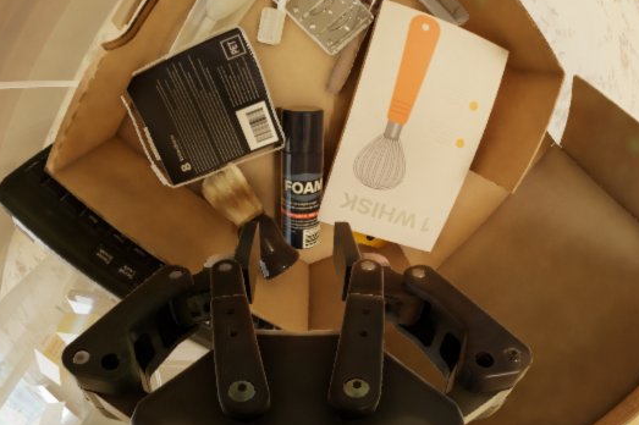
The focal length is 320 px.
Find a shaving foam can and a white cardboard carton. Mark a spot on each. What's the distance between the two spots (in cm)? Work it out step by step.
Shaving foam can: pixel (303, 202), depth ≈ 25.9 cm
White cardboard carton: pixel (419, 99), depth ≈ 22.3 cm
Gap in the image plane ≈ 11.9 cm
Depth gap = 25.9 − 22.3 = 3.6 cm
Total distance = √(gap in the image plane² + depth gap²) = √(11.9² + 3.6²) = 12.4 cm
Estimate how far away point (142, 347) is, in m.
0.094
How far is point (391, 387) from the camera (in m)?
0.066
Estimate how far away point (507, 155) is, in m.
0.204
